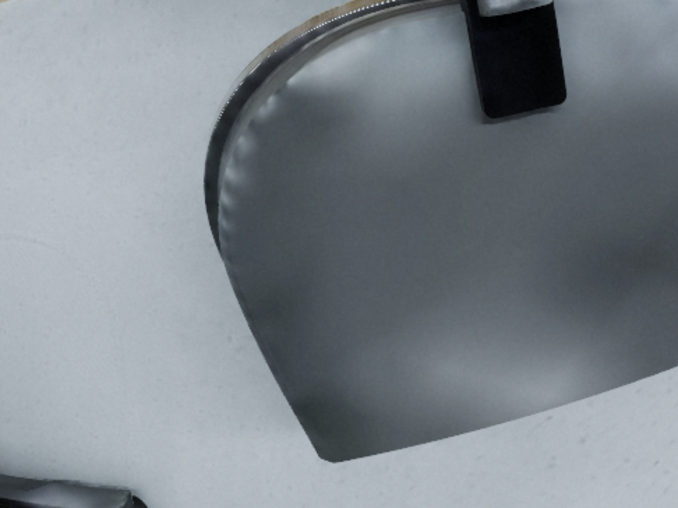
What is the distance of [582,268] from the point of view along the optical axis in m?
0.174

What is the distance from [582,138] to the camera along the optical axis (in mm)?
154

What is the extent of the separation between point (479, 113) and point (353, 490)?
0.222 metres

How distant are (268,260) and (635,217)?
10.5 cm

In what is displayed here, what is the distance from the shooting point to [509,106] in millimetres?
145

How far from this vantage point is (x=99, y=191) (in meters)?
0.308

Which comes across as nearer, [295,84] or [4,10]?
[295,84]

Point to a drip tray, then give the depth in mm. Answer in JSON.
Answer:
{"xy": [348, 218], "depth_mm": 163}

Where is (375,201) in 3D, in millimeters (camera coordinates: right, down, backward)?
(10, -13, -161)

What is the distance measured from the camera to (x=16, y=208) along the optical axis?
32.3 centimetres

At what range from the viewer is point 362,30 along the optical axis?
0.482ft

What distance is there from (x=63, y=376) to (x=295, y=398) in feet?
0.670

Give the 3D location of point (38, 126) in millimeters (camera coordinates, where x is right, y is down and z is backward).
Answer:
(-165, -64, -311)

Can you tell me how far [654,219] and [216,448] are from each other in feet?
0.806

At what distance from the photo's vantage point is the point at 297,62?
0.153 meters

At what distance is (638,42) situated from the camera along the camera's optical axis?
0.466ft

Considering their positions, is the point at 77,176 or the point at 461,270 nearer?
the point at 461,270
